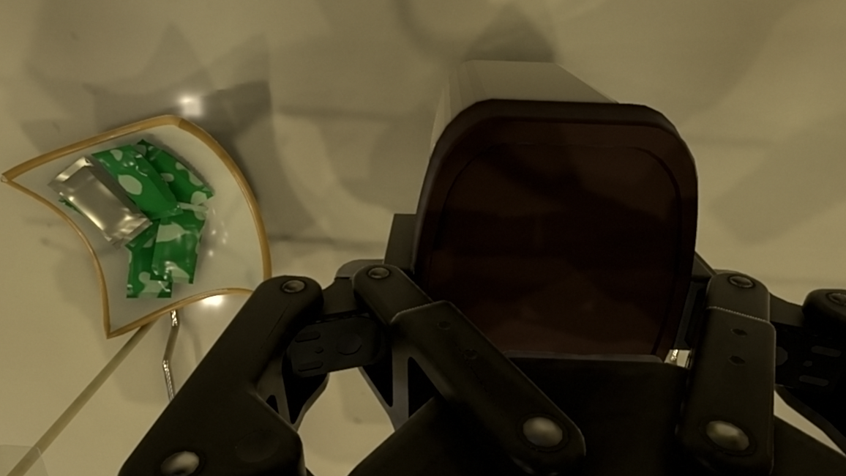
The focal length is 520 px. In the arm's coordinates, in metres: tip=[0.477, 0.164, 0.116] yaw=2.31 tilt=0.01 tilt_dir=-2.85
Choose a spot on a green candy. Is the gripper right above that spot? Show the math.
Green candy: pixel (156, 202)
Where the gripper would land: (502, 175)
Offset right in the picture ≈ -0.152 m
Offset up in the picture ≈ -0.015 m
Picture right, in the arm's axes = (cos(yaw), sin(yaw)) = (cos(2.31), sin(2.31)) = (-0.674, 0.739)
Picture up, in the arm's axes = (-sin(yaw), cos(yaw)) = (-0.739, -0.674)
Move = offset right · picture right + offset up · picture up = -0.152 · (-0.674, 0.739) + (-0.015) · (-0.739, -0.674) = (0.114, -0.102) m
Target = tip + move = (0.477, 0.164) + (0.114, -0.102) = (0.591, 0.062) m
Length of the move = √(0.114² + (-0.102)²) = 0.153 m
Lined up (within 0.02 m)? 0.153 ≥ 0.02, so no
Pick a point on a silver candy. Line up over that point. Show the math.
Silver candy: pixel (72, 184)
Where the gripper would land: (502, 175)
Offset right in the picture ≈ -0.182 m
Offset up in the picture ≈ -0.006 m
Picture right, in the arm's axes = (cos(yaw), sin(yaw)) = (cos(2.31), sin(2.31)) = (-0.674, 0.739)
Picture up, in the arm's axes = (-sin(yaw), cos(yaw)) = (-0.739, -0.674)
Move = offset right · picture right + offset up · picture up = -0.182 · (-0.674, 0.739) + (-0.006) · (-0.739, -0.674) = (0.127, -0.130) m
Target = tip + move = (0.477, 0.164) + (0.127, -0.130) = (0.604, 0.034) m
Length of the move = √(0.127² + (-0.130)²) = 0.182 m
Lined up before the move (within 0.02 m)? 0.182 ≥ 0.02, so no
